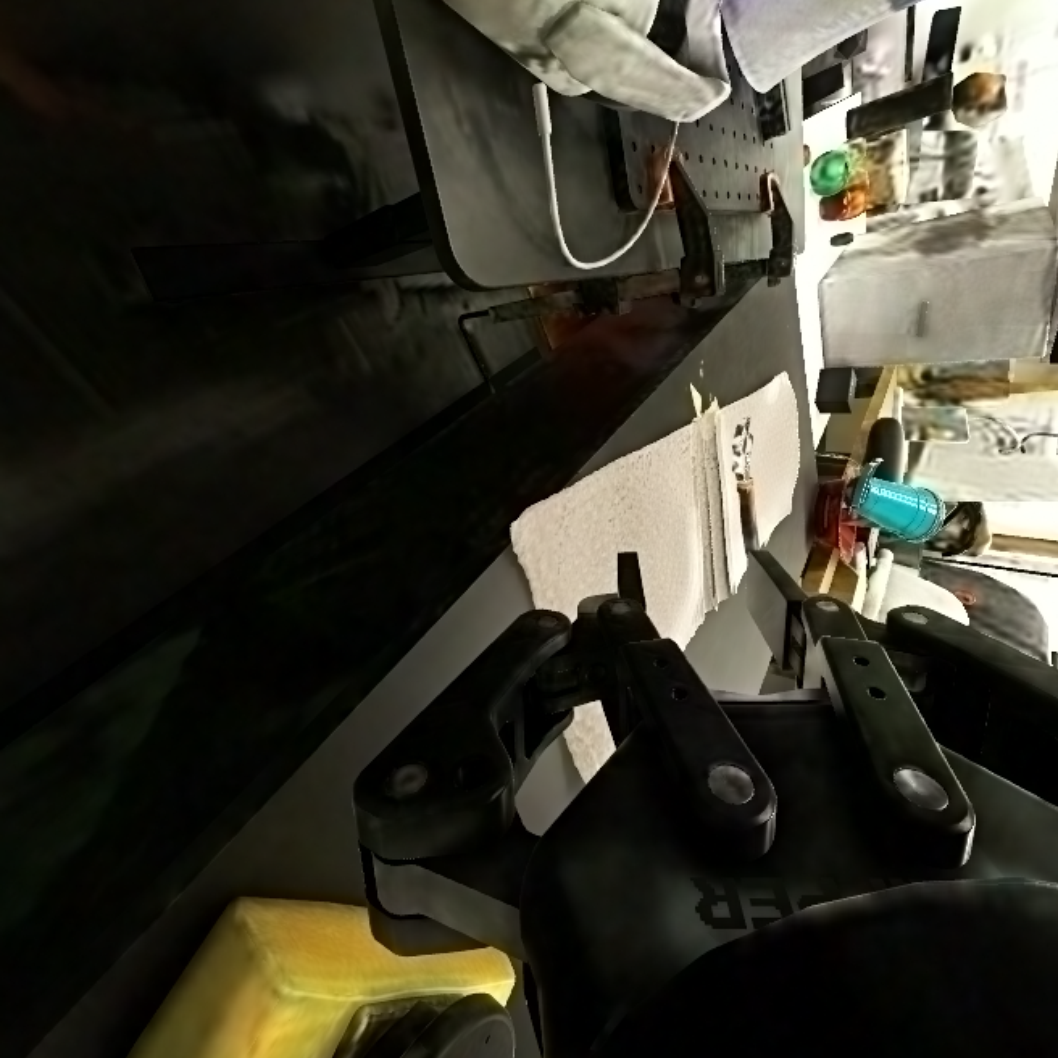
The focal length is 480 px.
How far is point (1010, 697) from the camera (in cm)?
9.3
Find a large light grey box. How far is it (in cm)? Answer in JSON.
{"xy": [866, 299], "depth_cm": 105.7}
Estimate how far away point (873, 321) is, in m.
1.074
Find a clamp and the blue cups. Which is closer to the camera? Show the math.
Clamp: pixel (707, 281), depth ≈ 35.2 cm
Blue cups: pixel (916, 507), depth ≈ 77.7 cm
Compare the depths: 35.2 < 77.7
Closer: clamp
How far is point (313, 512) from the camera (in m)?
0.877
